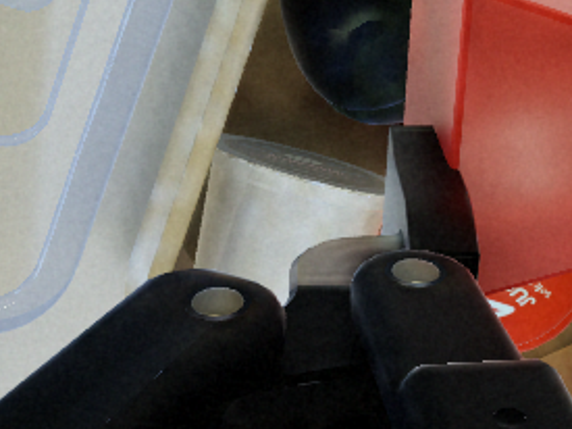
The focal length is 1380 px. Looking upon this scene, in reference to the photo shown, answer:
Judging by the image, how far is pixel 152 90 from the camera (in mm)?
348

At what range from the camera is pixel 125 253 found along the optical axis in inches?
14.45

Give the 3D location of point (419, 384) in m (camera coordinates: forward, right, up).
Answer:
(0.104, 0.010, -0.013)

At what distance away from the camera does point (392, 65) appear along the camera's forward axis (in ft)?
0.945

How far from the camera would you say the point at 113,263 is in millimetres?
368

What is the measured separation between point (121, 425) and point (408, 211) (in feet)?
0.160

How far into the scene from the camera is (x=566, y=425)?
9.8cm

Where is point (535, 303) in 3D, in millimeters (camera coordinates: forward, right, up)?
(316, 57, -20)

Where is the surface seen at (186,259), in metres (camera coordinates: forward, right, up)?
(0.359, -0.026, -0.012)

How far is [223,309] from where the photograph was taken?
121 mm

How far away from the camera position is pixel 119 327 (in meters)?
0.118

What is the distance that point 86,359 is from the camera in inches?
4.46

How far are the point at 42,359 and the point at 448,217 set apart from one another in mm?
254

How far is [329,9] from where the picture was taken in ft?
0.952
